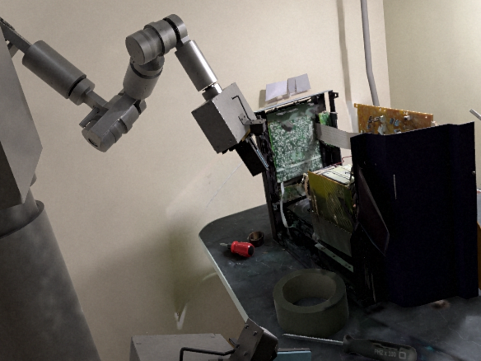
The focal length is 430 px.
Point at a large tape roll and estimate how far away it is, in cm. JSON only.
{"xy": [325, 283], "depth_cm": 75.6}
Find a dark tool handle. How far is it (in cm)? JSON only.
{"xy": [367, 349], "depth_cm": 62.3}
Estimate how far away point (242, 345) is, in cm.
33.6
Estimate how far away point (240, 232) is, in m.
1.065
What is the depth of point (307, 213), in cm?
94.3
